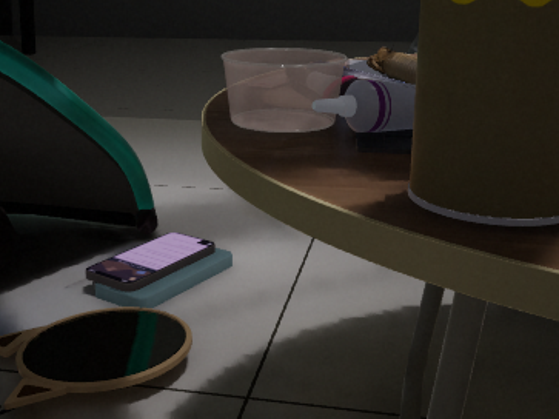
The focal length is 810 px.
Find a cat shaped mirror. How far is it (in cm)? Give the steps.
Pixel: (74, 362)
Endpoints: (17, 369), (190, 331)
Size in the image = sqrt((190 - 17)^2 + (369 - 331)^2) = 177 px
Actual size: about 16.1 cm
Depth = focal length * actual size / size in the image = 810 * 16.1 / 177 = 73.7 cm
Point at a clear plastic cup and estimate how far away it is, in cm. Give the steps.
Pixel: (268, 79)
Endpoints: (226, 90), (339, 90)
Size in the image = 339 - 226 = 113 px
Actual size: about 6.0 cm
Depth = focal length * actual size / size in the image = 810 * 6.0 / 113 = 43.0 cm
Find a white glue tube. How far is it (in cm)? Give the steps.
Pixel: (384, 102)
Endpoints: (380, 80), (380, 130)
Size in the image = 130 - 80 = 50 px
Actual size: about 2.5 cm
Depth = focal length * actual size / size in the image = 810 * 2.5 / 50 = 40.5 cm
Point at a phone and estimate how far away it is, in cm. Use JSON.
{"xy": [174, 256], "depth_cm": 94.7}
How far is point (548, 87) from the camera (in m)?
0.272
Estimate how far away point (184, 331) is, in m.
0.773
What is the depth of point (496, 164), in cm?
27.9
